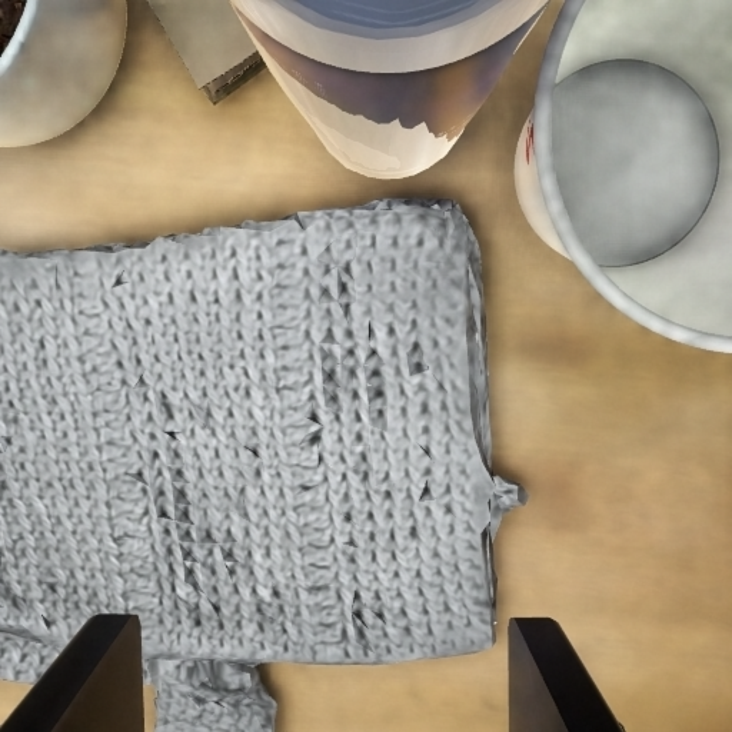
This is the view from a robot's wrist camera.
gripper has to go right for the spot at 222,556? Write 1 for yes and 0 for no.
0

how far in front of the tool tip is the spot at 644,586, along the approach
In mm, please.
Still 120mm.

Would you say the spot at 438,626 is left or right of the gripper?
Right, I think.

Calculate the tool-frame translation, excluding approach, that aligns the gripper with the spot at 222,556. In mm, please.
In the tool frame, pointing the fingers straight at the spot at 222,556 calls for a shift of 39mm left and 29mm down.

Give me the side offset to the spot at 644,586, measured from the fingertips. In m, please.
0.094m right, roughly.

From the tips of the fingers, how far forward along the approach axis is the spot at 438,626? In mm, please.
117mm.

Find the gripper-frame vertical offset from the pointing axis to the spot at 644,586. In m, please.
Shift 0.040m down.

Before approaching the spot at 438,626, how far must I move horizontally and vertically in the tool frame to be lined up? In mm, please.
It's 28mm right and 52mm down in the gripper's frame.

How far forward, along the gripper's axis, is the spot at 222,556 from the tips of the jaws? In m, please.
I'd say 0.117m.

